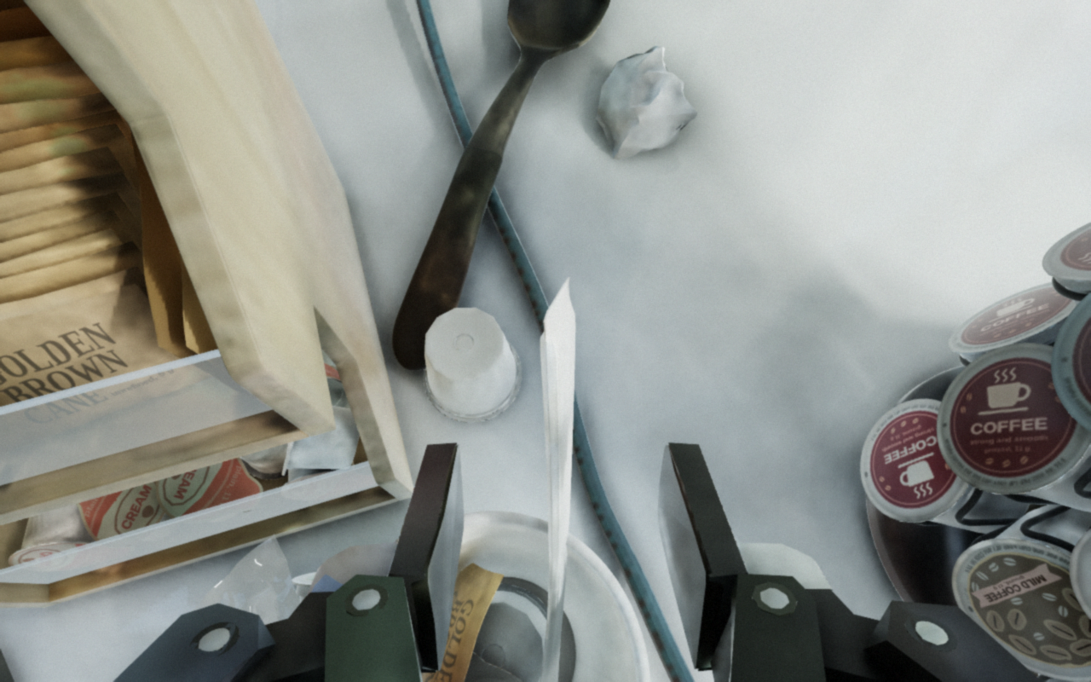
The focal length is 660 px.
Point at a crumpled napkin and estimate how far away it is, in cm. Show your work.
Position in the image: (642, 110)
Edges: (598, 122), (683, 85)
Apparent size = sqrt((683 - 598)^2 + (122 - 85)^2) = 93 px
True size: about 5.3 cm
Depth = focal length * true size / apparent size = 660 * 5.3 / 93 = 37.6 cm
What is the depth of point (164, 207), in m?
0.131
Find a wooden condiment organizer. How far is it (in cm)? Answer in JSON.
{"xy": [212, 71], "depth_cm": 16.6}
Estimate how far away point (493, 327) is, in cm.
29.7
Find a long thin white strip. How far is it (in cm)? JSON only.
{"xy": [562, 332], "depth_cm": 13.3}
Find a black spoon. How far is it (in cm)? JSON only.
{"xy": [458, 214], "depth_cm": 33.6}
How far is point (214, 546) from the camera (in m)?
0.294
